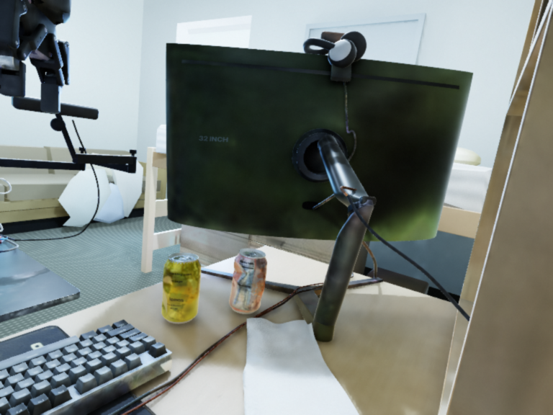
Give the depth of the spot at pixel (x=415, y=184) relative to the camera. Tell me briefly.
Around 76.9cm.
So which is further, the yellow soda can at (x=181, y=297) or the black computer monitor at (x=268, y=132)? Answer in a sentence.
The black computer monitor is more distant.
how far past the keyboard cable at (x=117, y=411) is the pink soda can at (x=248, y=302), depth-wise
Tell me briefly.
25.6cm farther.
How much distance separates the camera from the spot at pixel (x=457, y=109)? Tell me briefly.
About 75.6cm.
